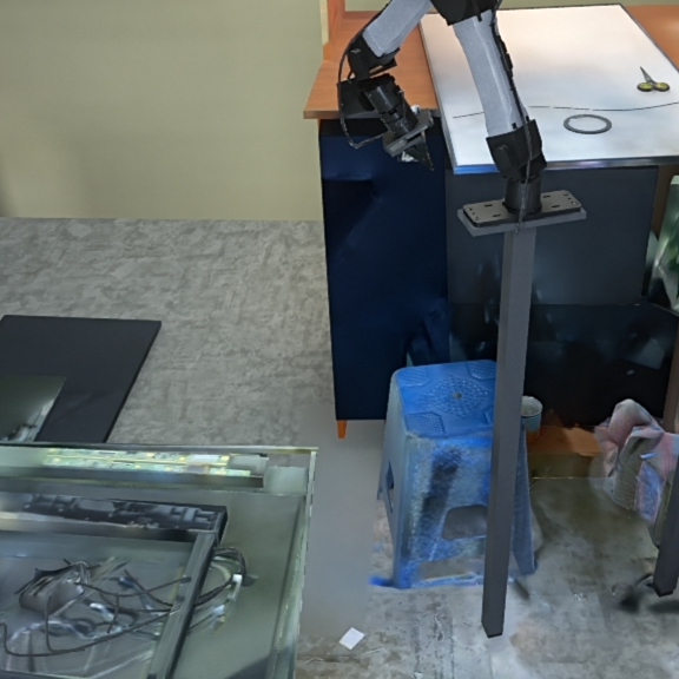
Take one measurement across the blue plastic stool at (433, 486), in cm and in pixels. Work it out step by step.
Actual size: about 49.8 cm
Endpoints: (429, 559), (441, 364)
Size in pixels = sqrt((441 - 429)^2 + (559 - 364)^2) = 195 px
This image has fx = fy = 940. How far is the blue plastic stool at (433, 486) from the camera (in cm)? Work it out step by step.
Depth = focal length * actual size / size in pixels = 940 * 49.8 / 195 = 240.1 cm
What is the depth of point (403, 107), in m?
1.72
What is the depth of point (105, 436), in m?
2.97
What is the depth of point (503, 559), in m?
2.16
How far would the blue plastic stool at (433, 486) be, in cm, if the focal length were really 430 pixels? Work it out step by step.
Depth = focal length * actual size / size in pixels = 430 * 49.8 / 195 = 109.8 cm
